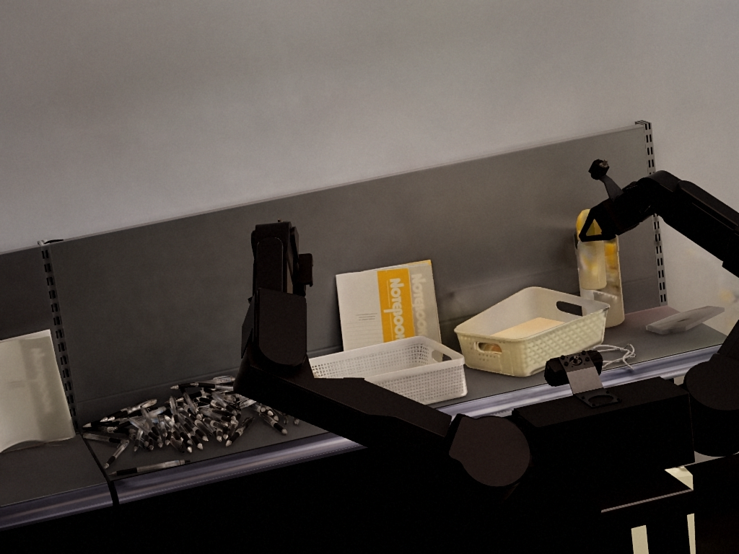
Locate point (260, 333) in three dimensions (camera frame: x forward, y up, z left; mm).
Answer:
(3038, -88, 168)

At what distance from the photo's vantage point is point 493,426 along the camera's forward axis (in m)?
3.033

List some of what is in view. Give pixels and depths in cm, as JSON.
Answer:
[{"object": "bottle", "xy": [597, 278], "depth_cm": 366.8}, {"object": "grey slab", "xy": [683, 318], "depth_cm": 379.3}]

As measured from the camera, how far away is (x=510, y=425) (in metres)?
3.039

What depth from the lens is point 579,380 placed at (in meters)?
3.149

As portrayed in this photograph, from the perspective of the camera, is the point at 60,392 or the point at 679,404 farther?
the point at 60,392

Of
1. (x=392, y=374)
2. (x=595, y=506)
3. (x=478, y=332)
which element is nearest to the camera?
(x=595, y=506)

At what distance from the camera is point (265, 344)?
3.024 m

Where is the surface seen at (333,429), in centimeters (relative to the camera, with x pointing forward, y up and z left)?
(304.5, -23.7, 5.7)

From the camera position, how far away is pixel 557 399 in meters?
3.129

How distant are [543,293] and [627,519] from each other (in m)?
0.903

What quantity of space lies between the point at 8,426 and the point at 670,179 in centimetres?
127.5

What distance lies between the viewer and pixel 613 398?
3.093 meters

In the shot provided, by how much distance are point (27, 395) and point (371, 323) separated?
65.8 centimetres

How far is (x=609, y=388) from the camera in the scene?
3152 mm

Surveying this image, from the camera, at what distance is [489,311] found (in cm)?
375.8

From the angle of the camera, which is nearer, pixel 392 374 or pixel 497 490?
pixel 497 490

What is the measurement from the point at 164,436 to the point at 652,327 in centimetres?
97.2
